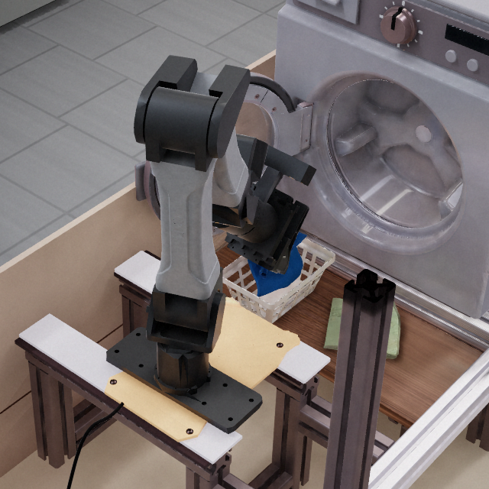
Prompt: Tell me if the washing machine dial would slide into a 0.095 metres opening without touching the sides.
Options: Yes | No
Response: Yes

